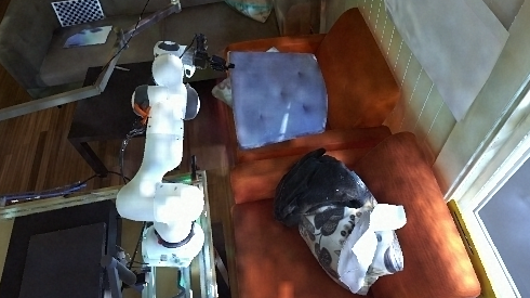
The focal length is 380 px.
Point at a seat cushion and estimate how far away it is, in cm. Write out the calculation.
Pixel: (292, 82)
Edges: (231, 101), (326, 91)
Size in pixels = √((326 - 231)² + (101 - 91)²) = 96 px
True size ≈ 40.8 cm
Depth = focal length × true size / size in pixels = 380 × 40.8 / 96 = 161.5 cm
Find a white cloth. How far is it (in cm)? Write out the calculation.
Pixel: (359, 260)
Edges: (339, 279), (391, 204)
Size in pixels = √((391 - 339)² + (279 - 204)²) = 91 px
True size ≈ 31.9 cm
Depth = focal length × true size / size in pixels = 380 × 31.9 / 91 = 133.2 cm
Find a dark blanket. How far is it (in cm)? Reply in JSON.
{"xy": [305, 191], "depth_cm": 142.5}
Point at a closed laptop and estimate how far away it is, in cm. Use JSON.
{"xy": [63, 282], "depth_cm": 123.1}
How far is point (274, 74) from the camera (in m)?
1.651
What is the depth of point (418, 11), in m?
1.302
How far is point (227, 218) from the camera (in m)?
2.231
